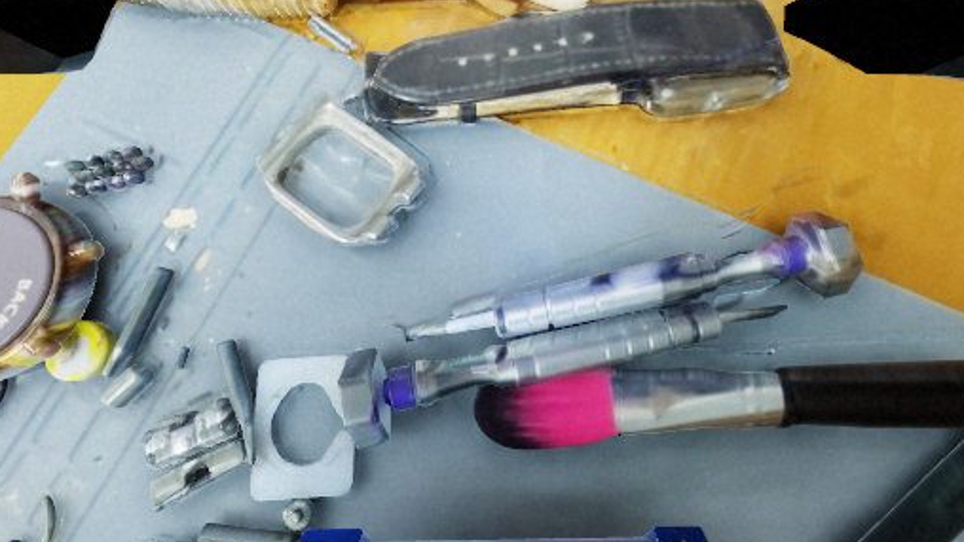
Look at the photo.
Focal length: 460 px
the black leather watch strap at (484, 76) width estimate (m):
0.027
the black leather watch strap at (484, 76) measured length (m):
0.114
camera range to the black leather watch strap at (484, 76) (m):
0.124
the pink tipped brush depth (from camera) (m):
0.108
